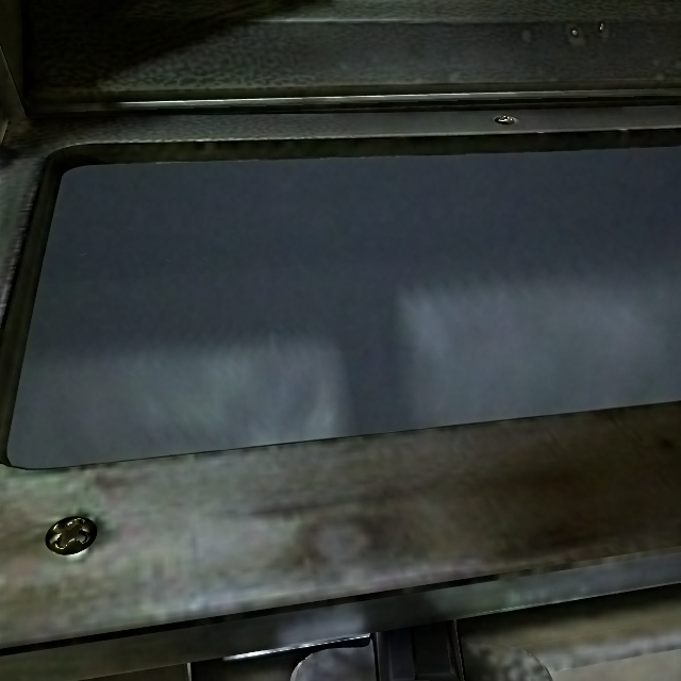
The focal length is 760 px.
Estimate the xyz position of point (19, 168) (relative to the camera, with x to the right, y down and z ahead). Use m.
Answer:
(-0.087, -0.047, 0.206)

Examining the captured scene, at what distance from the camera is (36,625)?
93 mm

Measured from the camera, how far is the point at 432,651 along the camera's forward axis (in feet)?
0.35

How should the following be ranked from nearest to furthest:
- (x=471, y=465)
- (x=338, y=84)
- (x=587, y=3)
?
(x=471, y=465)
(x=338, y=84)
(x=587, y=3)

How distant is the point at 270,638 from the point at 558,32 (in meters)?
0.25

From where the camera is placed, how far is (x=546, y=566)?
0.10 m

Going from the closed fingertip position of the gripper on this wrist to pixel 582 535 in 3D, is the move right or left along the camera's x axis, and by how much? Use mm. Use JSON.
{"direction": "right", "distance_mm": 24}

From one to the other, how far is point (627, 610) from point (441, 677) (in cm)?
6.0

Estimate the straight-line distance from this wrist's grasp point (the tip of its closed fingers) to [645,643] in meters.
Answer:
0.05

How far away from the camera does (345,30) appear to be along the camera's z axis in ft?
0.87

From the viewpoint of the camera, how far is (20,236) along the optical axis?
0.573 ft

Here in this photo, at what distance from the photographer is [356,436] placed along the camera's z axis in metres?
0.12

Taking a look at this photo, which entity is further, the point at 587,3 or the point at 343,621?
the point at 587,3

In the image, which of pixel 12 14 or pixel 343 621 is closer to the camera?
pixel 343 621

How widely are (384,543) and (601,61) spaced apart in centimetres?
23.5

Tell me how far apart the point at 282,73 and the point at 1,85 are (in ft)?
0.29

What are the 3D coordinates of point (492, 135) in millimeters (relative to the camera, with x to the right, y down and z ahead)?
(50, -67, 249)

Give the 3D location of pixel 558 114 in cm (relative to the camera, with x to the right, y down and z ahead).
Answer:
(7.8, -8.1, 27.0)

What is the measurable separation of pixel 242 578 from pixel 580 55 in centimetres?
24.6

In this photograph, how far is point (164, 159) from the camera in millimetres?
229

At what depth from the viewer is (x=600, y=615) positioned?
143mm

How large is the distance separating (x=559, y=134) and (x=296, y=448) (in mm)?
177

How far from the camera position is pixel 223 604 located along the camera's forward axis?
97 mm

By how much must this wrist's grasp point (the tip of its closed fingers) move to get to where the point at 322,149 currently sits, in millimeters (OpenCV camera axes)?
(-17, -101, 100)

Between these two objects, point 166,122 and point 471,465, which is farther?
point 166,122

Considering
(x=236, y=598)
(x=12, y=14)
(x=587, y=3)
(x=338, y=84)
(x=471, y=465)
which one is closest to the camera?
(x=236, y=598)

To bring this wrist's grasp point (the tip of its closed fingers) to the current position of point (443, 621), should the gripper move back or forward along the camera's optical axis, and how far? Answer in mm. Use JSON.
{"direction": "back", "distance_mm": 28}
